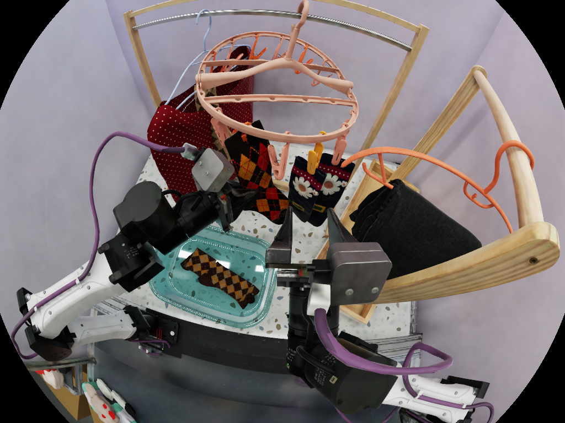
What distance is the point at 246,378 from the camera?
45.5 centimetres

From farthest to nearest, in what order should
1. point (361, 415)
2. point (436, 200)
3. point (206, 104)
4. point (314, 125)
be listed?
point (314, 125) → point (436, 200) → point (361, 415) → point (206, 104)

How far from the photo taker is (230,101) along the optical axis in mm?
309

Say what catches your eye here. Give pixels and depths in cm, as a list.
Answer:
- light blue hanger (200, 55): 31.5 cm
- pink round clip hanger (283, 60): 30.8 cm
- dark daisy sock (300, 179): 39.8 cm
- wooden clothes rack (439, 280): 16.9 cm
- orange hanger (377, 150): 25.4 cm

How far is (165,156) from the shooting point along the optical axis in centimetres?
36.1

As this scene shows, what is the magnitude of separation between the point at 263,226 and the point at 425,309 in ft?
2.13

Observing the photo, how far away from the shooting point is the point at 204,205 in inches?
11.50

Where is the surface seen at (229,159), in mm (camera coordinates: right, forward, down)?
(-130, 490, -129)

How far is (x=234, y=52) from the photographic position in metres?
0.43

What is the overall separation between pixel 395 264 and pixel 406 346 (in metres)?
0.46

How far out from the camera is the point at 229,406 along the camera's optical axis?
0.41m

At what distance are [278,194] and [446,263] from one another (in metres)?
0.36

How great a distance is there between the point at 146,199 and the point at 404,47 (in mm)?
444

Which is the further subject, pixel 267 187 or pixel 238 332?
pixel 238 332

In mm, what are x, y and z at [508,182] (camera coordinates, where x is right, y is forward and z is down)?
(561, 286, -72)

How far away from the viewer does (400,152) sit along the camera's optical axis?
0.761 ft

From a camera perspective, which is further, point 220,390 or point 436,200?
point 436,200

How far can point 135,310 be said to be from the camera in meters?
0.40
